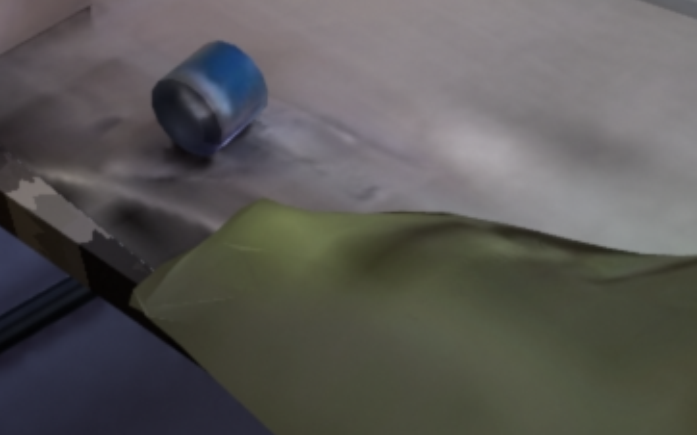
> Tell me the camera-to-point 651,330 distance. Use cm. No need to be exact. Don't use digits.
Twenty-one centimetres.
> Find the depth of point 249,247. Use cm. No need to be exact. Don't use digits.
Twenty-five centimetres.
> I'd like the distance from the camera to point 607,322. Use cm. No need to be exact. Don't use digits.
Twenty-two centimetres.
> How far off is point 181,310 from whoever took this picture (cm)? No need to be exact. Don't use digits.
Twenty-five centimetres.
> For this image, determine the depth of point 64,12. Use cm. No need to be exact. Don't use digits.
Thirty-five centimetres.
